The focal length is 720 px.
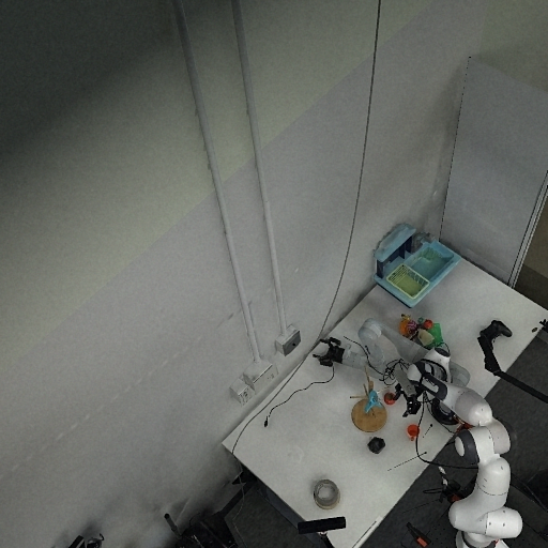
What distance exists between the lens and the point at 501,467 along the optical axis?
2.451 m

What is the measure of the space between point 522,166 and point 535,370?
1501 mm

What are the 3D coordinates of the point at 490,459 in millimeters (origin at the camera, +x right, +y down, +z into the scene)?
(741, 635, 2475)

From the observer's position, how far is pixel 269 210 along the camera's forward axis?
248.5 cm

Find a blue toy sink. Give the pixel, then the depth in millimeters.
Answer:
(417, 253), 3753 millimeters

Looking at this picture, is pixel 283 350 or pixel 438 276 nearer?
pixel 283 350

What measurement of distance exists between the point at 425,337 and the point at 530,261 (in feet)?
3.079

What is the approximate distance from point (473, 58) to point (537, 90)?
318mm

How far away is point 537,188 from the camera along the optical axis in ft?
10.740

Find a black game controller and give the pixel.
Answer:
(499,325)

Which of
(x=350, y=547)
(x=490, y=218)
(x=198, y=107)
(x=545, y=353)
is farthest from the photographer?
(x=545, y=353)

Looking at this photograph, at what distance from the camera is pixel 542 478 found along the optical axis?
3847 mm

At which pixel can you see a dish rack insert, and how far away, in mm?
(402, 282), 3679 mm

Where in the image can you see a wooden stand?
(367,422)

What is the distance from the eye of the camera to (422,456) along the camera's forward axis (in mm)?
3224

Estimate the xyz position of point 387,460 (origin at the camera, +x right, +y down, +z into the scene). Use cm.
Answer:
(50.8, 83.2, 322.8)

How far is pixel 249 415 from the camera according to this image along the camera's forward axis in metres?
3.411

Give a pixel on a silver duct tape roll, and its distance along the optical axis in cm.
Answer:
[322,503], 309.2 cm

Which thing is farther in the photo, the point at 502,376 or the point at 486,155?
the point at 486,155

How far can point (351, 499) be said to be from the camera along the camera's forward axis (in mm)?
3148

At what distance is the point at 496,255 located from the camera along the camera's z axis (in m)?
3.724

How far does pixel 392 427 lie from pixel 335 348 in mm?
464
